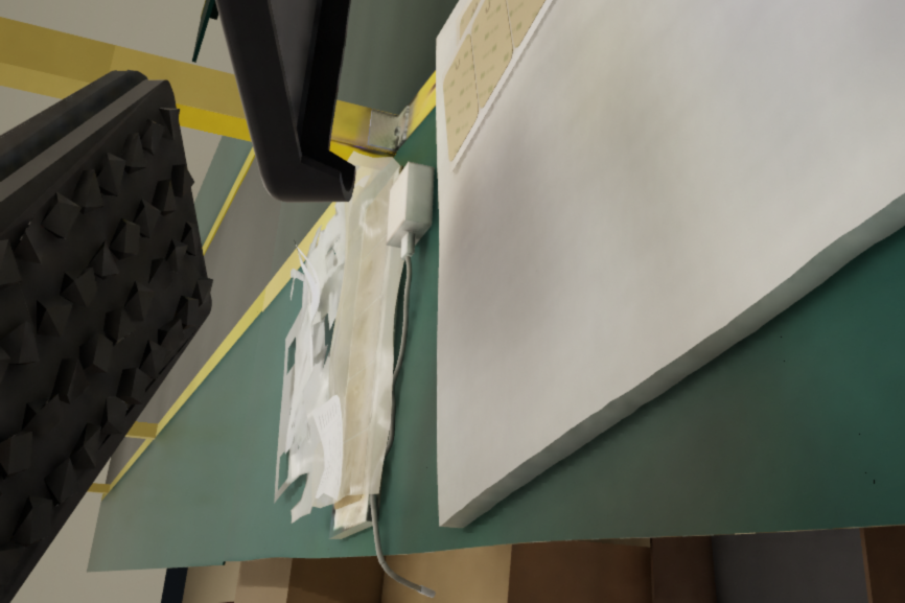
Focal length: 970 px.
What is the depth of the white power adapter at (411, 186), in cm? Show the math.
Physical size ≈ 5.6 cm
Opposite edges: (408, 231), (413, 162)
Size in the image = sqrt((413 - 408)^2 + (231 - 162)^2) = 69 px
Distance = focal length * physical size / size in the image = 970 * 5.6 / 69 = 78.7 cm
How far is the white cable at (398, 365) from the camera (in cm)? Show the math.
Physical size ≈ 14.5 cm
Opposite edges: (389, 452), (410, 258)
Size in the image = sqrt((410 - 389)^2 + (452 - 258)^2) = 195 px
Distance = focal length * physical size / size in the image = 970 * 14.5 / 195 = 72.1 cm
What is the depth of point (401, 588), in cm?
137.1
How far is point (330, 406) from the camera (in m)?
0.786
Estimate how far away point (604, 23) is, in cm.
47.8
